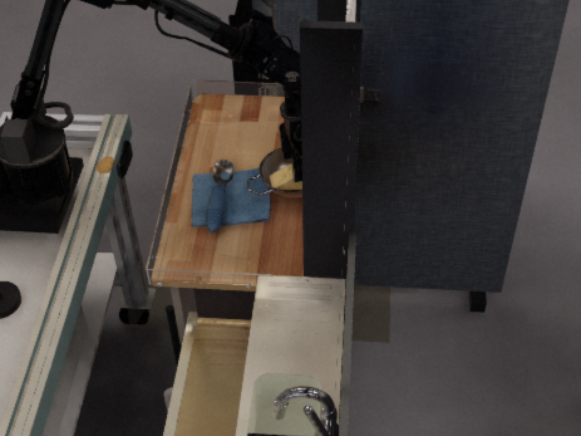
> What's the range from the camera to pixel column 220, row 199? I need it in m. No need to be exact.
I'd estimate 1.2 meters.
> What's the distance from my viewpoint to the spoon near column 213, row 210? I need it in m. No need to be exact.
It's about 1.2 meters away.
> How far do you reckon pixel column 172, row 72 is from the spoon near column 213, row 210? I need it in m. No need to be exact.
It's about 1.2 meters.
> i need the depth for pixel column 398, row 410
I need it in m. No need to be exact.
It's about 1.6 meters away.
> Can you tell how far pixel column 577, row 107 is from the camera? I need it in m. No need to be exact.
About 2.2 meters.
> Estimate how far pixel column 220, row 199 lies from pixel column 73, row 65 in the physical scene. I need it in m. No need to be exact.
approx 1.3 meters
> Which object lies further away from the lens, pixel column 73, row 65 or pixel column 70, row 145?
Pixel column 73, row 65 is farther.
